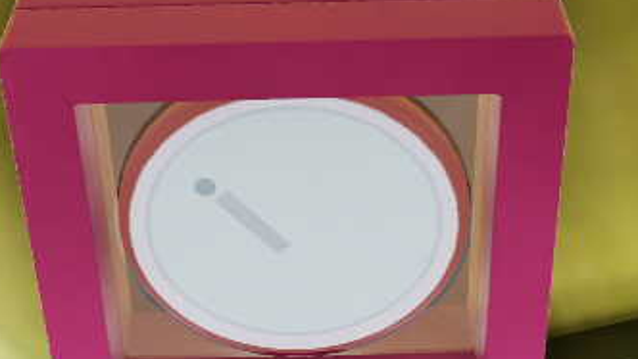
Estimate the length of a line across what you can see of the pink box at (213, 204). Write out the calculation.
Physical size ≈ 6.7 cm
Edge pixels: (23, 209), (559, 197)
Size in pixels = √((559 - 23)² + (209 - 197)²) = 536 px
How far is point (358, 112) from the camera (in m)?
0.163
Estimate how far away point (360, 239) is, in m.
0.174
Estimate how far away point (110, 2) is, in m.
0.158
